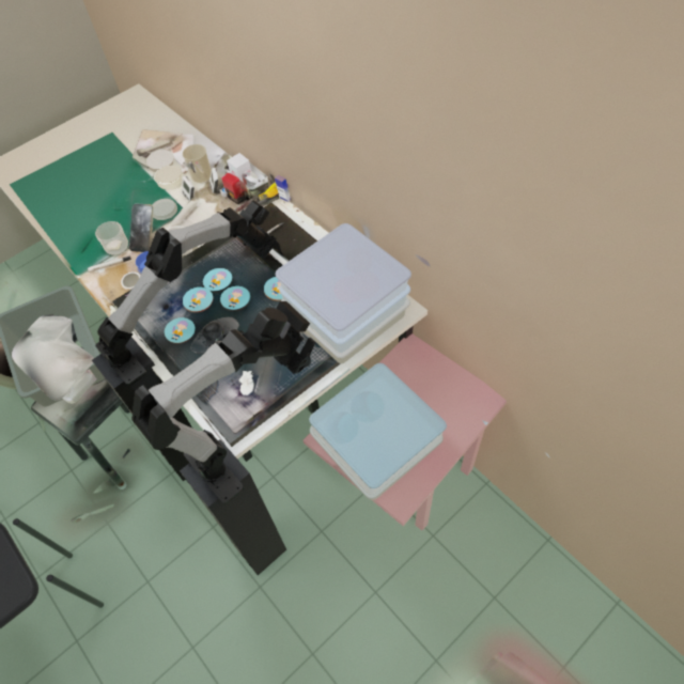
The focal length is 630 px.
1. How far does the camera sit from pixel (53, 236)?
About 2.29 metres
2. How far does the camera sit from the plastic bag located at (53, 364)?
About 2.11 metres
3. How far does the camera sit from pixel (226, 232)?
About 1.89 metres
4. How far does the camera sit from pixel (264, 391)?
About 1.86 metres
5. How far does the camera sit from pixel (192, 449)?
About 1.53 metres
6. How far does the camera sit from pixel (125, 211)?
About 2.35 metres
